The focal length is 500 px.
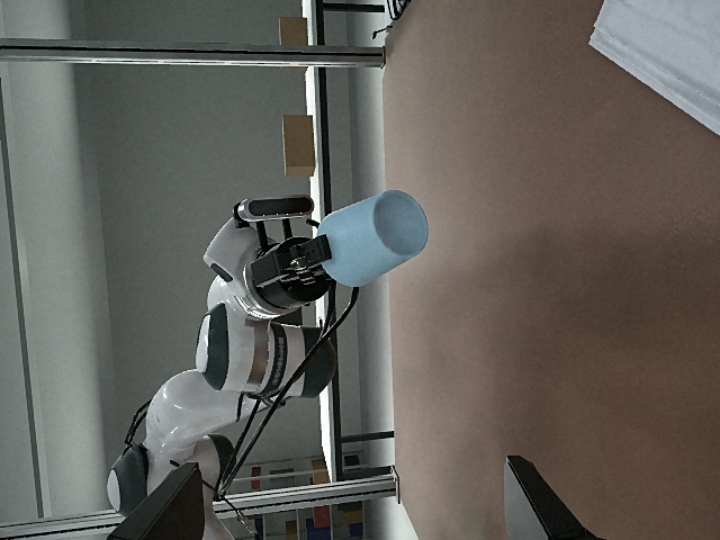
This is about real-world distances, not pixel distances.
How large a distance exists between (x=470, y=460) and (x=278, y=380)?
378 millimetres

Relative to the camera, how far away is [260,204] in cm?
56.1

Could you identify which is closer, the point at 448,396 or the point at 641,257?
the point at 641,257

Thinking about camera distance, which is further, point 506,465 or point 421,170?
point 421,170

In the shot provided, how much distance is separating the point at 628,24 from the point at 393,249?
0.261 m

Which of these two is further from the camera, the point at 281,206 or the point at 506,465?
the point at 281,206

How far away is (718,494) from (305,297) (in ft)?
1.275

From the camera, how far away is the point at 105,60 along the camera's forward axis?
3.837ft

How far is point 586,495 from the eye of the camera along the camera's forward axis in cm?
51.1

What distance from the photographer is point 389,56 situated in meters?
1.220

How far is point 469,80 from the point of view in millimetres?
751

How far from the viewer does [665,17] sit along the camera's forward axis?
36.8 cm

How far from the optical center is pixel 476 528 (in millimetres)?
816

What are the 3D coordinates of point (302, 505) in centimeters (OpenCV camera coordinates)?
(-15.2, 61.9, 132.6)

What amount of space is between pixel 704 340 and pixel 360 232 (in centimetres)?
26.3

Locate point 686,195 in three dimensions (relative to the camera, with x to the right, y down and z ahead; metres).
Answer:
(0.239, -0.055, 0.369)

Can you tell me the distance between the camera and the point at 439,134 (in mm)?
896
